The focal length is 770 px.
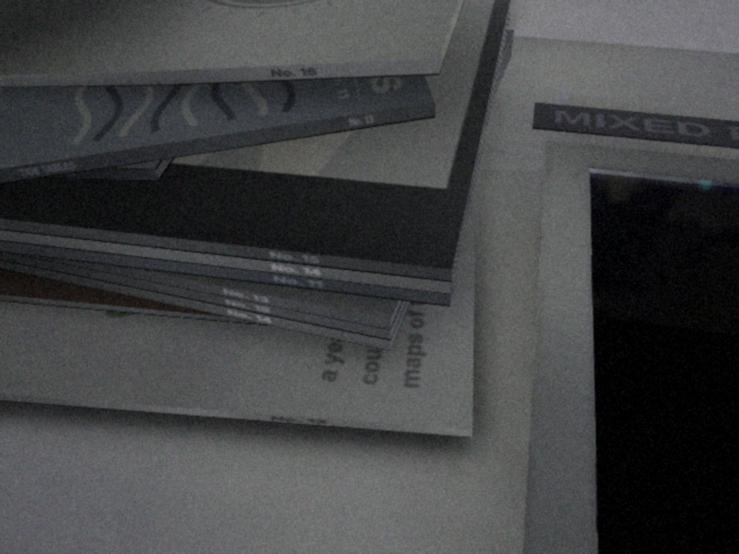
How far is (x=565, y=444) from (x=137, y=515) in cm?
12.0

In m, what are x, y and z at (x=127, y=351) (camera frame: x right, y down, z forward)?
(-0.075, 0.023, 0.240)

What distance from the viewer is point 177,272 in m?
0.24

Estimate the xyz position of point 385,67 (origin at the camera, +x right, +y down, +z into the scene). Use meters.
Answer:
(0.004, -0.060, 0.221)

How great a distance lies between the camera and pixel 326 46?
233 mm

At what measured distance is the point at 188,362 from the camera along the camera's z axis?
0.774 ft

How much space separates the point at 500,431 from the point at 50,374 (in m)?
0.14

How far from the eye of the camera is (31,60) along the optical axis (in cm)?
25.8

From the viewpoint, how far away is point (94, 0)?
0.29 metres

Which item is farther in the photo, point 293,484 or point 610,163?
point 610,163

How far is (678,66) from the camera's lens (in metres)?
0.41

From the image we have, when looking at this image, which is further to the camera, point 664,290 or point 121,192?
point 664,290

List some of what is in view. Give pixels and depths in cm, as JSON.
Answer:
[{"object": "reddish-brown magazine", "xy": [9, 279], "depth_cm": 26.1}]

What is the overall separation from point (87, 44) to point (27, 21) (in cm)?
4.2

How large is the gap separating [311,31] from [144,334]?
109 millimetres

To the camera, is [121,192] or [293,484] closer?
[293,484]

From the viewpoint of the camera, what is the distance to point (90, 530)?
0.20 m

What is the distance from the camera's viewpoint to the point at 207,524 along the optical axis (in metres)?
0.20
